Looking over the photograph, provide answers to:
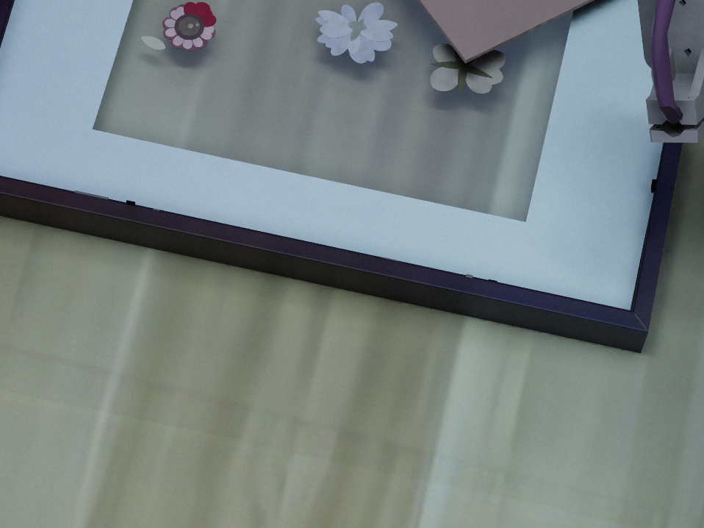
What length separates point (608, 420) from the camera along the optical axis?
1226mm

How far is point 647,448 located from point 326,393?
0.140m

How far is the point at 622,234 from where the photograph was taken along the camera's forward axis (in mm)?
1242

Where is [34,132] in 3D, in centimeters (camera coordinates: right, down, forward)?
(-14.0, -5.8, 124.8)

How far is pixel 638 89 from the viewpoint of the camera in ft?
4.174

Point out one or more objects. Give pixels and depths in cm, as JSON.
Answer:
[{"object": "white pressed flower", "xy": [343, 26], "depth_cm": 127.7}, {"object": "red pink flower", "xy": [192, 22], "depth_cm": 127.4}, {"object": "pressed star flower", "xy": [447, 60], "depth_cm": 127.3}]

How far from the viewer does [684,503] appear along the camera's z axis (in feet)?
3.977

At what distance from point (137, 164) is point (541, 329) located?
7.51 inches

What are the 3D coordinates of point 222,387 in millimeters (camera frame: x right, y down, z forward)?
(-56, 53, 1224)

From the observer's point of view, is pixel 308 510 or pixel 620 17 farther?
pixel 620 17

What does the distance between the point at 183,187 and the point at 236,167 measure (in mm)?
25

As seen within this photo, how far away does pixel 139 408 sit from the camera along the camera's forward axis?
1.218 metres

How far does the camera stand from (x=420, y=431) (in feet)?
4.002

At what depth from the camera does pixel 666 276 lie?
1257mm

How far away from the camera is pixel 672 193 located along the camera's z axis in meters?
1.246

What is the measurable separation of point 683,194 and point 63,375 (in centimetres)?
28.9
